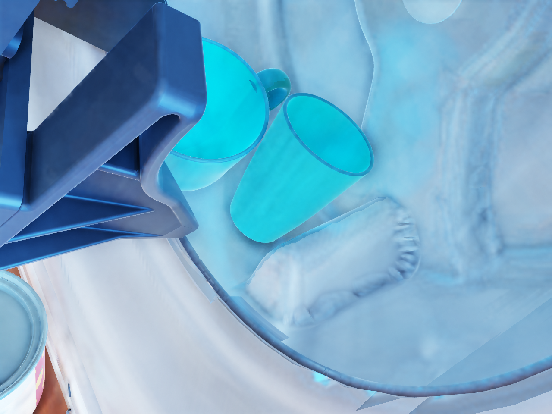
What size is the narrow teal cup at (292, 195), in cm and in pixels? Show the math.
Actual span ≈ 6.0 cm
Opposite edges: (266, 242), (342, 110)
Span in pixels = √((342 − 266)² + (242 − 110)²) = 152 px
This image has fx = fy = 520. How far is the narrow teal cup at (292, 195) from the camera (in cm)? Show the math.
Depth = focal length × actual span ÷ span in pixels = 520 × 6.0 ÷ 152 = 20.5 cm
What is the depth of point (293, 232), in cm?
22.8
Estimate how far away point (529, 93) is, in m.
0.172
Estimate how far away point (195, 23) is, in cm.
9.7
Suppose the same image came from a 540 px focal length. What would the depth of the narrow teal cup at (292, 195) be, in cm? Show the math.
Depth = focal length × actual span ÷ span in pixels = 540 × 6.0 ÷ 152 = 21.3 cm
